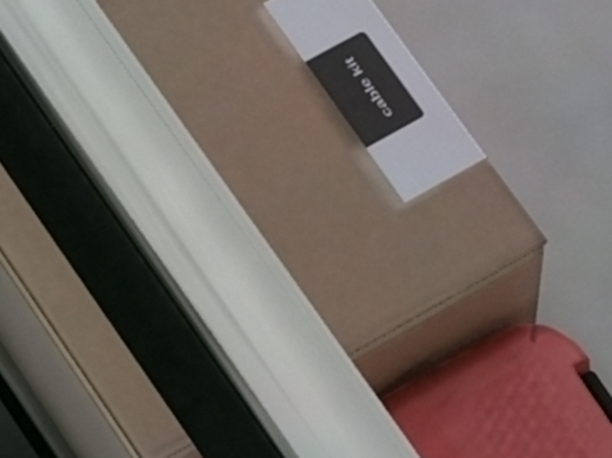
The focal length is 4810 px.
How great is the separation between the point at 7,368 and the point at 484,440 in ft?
0.826

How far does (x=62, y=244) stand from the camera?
2039 millimetres

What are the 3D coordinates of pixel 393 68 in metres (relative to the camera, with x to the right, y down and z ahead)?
(0.042, -0.077, 2.300)

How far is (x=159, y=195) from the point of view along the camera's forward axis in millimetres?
1926

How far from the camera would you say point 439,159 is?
2277 mm

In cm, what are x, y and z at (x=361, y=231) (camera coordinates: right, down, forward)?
(2.6, 0.1, 226.1)

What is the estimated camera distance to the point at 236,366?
1891 millimetres

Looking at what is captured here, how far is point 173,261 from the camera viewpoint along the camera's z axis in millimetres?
1912

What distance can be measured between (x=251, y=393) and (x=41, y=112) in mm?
152

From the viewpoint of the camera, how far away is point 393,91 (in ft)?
7.527

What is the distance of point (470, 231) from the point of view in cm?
226.0

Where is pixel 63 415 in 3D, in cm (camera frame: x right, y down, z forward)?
(-11.7, 9.0, 230.9)

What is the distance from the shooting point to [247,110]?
2.291 metres

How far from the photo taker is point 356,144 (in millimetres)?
2282
